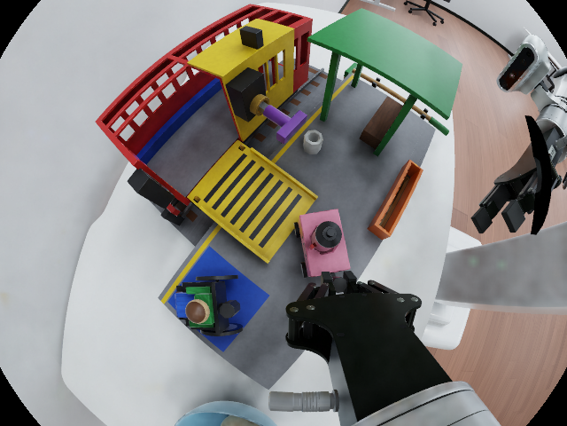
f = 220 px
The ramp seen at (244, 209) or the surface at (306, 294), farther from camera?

The ramp seen at (244, 209).

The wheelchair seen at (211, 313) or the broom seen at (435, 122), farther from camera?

The broom.

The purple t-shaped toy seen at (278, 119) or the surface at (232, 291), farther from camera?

The surface at (232, 291).

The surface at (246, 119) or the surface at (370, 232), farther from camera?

The surface at (370, 232).

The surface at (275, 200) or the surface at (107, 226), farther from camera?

The surface at (107, 226).

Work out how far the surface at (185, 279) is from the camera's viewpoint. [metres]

Around 0.243 m.

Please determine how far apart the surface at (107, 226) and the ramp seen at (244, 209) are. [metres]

Around 0.274 m.

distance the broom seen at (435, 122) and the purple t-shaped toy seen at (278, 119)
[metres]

Around 0.304 m.

